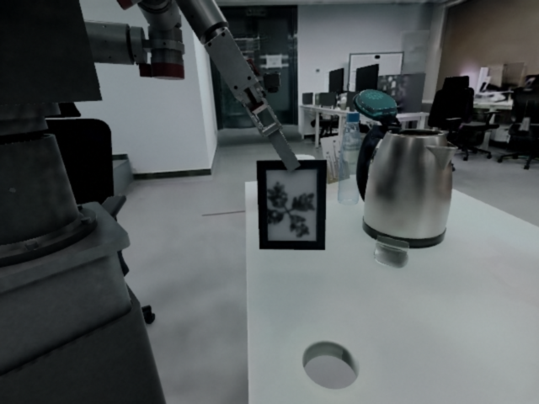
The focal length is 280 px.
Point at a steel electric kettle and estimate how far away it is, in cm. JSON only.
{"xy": [416, 218], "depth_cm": 49.7}
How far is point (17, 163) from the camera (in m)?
0.272
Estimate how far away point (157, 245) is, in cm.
216.7
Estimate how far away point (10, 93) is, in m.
0.195
